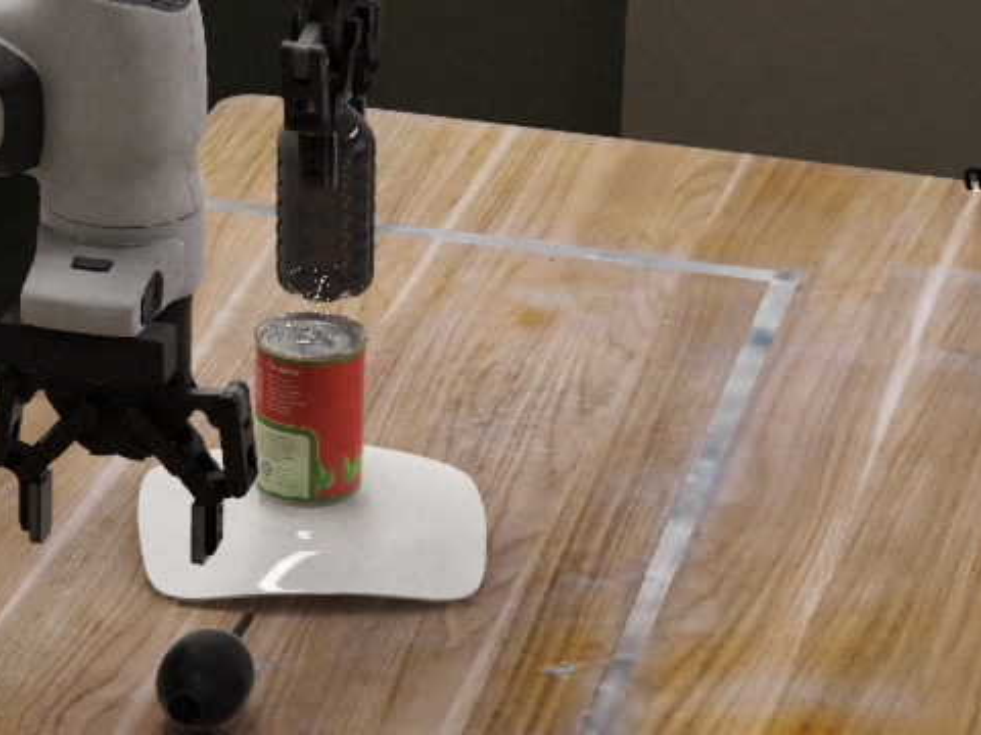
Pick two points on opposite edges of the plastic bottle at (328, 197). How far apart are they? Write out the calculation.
Actual size ≈ 5.7 cm
Endpoints: (277, 197), (374, 197)
Size in the image = 374 − 277 = 97 px
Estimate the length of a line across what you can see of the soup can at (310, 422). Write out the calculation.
Actual size ≈ 12.0 cm
Endpoints: (310, 312), (310, 508)
Size in the image = 508 − 312 = 196 px
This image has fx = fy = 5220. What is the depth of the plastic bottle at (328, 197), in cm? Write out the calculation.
Depth = focal length × actual size ÷ size in the image = 5220 × 5.7 ÷ 97 = 306.7 cm
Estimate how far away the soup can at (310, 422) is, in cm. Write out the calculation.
Depth = focal length × actual size ÷ size in the image = 5220 × 12.0 ÷ 196 = 319.6 cm
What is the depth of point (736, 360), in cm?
343.5
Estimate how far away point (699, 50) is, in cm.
493.2
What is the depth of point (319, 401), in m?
3.115
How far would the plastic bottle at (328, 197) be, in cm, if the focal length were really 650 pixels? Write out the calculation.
Depth = focal length × actual size ÷ size in the image = 650 × 5.7 ÷ 97 = 38.2 cm
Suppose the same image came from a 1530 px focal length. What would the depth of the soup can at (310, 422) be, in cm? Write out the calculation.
Depth = focal length × actual size ÷ size in the image = 1530 × 12.0 ÷ 196 = 93.7 cm
